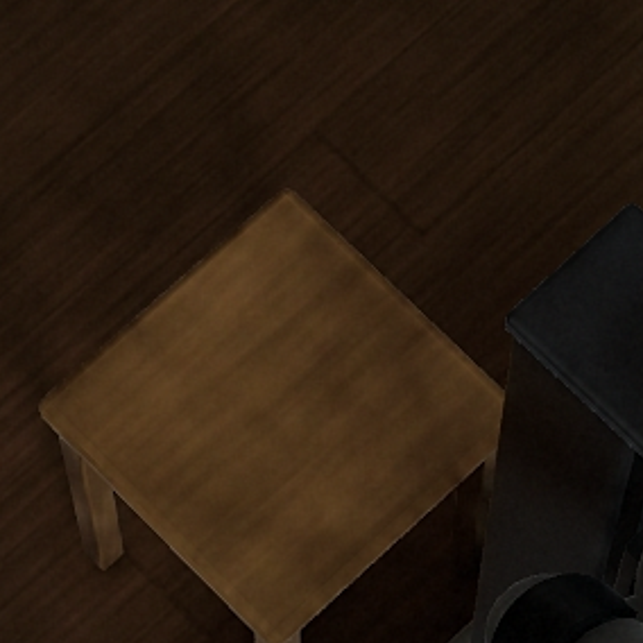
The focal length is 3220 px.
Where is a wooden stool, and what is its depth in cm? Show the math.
Location: (216, 447)
Edges: (181, 557), (433, 324)
Size in the image = √((433 − 181)² + (557 − 324)²) = 343 px
Physical size ≈ 29.9 cm
Distance = focal length × physical size / size in the image = 3220 × 29.9 / 343 = 280.7 cm
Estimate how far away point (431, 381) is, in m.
2.750
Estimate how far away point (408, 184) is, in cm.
326.7
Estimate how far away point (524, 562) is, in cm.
224.2
